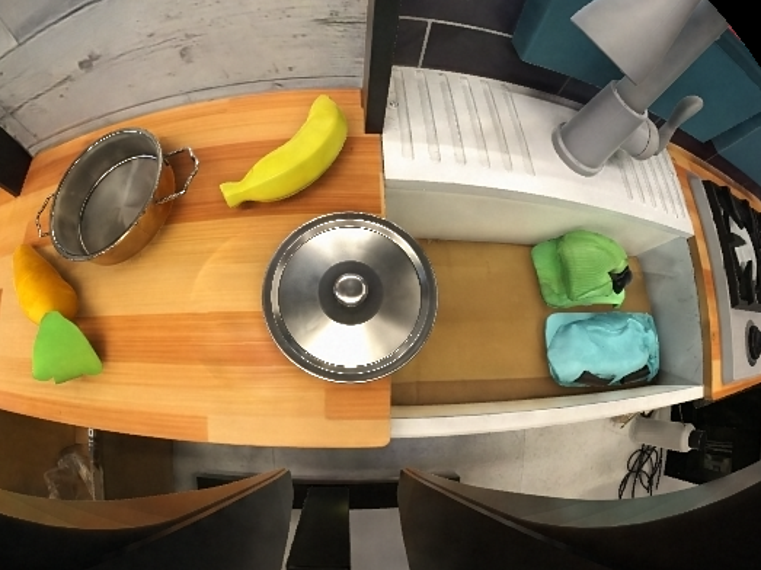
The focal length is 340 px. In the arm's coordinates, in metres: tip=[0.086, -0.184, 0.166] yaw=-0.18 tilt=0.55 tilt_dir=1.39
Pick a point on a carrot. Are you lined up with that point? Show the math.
Carrot: pixel (40, 304)
Spot straight below the gripper: (344, 425)
Offset right in the image ≈ -0.193 m
Offset up in the image ≈ 0.066 m
Image right, in the arm's axes = (cos(yaw), sin(yaw)) = (cos(-0.18), sin(-0.18)) = (0.984, -0.179)
Image up, in the arm's axes = (-sin(yaw), cos(yaw)) = (0.179, 0.984)
Move = offset right · image right + offset up · image up = -0.193 · (0.984, -0.179) + 0.066 · (0.179, 0.984) = (-0.178, 0.099) m
Target = tip + move = (0.086, -0.184) + (-0.178, 0.099) = (-0.092, -0.085) m
Length of the move = √((-0.178)² + 0.099²) = 0.204 m
Lined up (within 0.02 m)? 0.204 ≥ 0.02, so no
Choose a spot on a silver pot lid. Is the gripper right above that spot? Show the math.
Silver pot lid: pixel (344, 317)
Spot straight below the gripper: (344, 425)
Offset right in the image ≈ -0.001 m
Offset up in the image ≈ 0.059 m
Image right, in the arm's axes = (cos(yaw), sin(yaw)) = (cos(-0.18), sin(-0.18)) = (0.984, -0.179)
Image up, in the arm's axes = (-sin(yaw), cos(yaw)) = (0.179, 0.984)
Move = offset right · image right + offset up · image up = -0.001 · (0.984, -0.179) + 0.059 · (0.179, 0.984) = (0.010, 0.058) m
Target = tip + move = (0.086, -0.184) + (0.010, 0.058) = (0.096, -0.126) m
Length of the move = √(0.010² + 0.058²) = 0.059 m
Lined up (within 0.02 m)? 0.059 ≥ 0.02, so no
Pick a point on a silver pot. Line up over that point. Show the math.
Silver pot: pixel (131, 192)
Spot straight below the gripper: (344, 425)
Offset right in the image ≈ -0.153 m
Offset up in the image ≈ 0.152 m
Image right, in the arm's axes = (cos(yaw), sin(yaw)) = (cos(-0.18), sin(-0.18)) = (0.984, -0.179)
Image up, in the arm's axes = (-sin(yaw), cos(yaw)) = (0.179, 0.984)
Move = offset right · image right + offset up · image up = -0.153 · (0.984, -0.179) + 0.152 · (0.179, 0.984) = (-0.123, 0.177) m
Target = tip + move = (0.086, -0.184) + (-0.123, 0.177) = (-0.037, -0.007) m
Length of the move = √((-0.123)² + 0.177²) = 0.216 m
Lined up already (within 0.02 m)? 0.216 ≥ 0.02, so no
